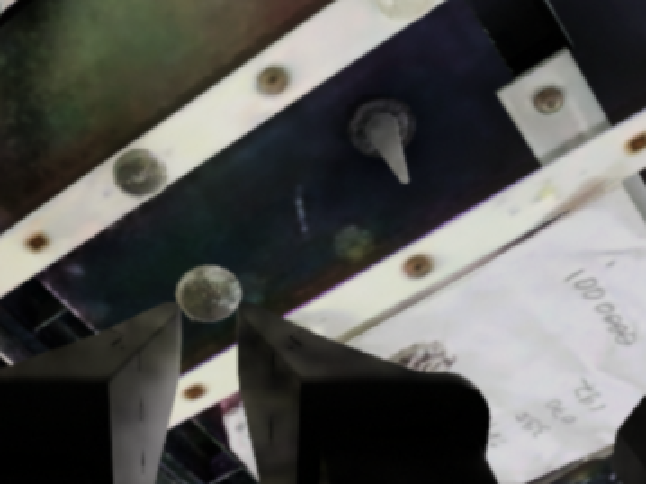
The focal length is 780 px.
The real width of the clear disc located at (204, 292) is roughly 1.5cm.
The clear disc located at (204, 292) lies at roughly 18.2cm from the camera.
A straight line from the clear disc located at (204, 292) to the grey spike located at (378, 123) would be 6.9cm long.
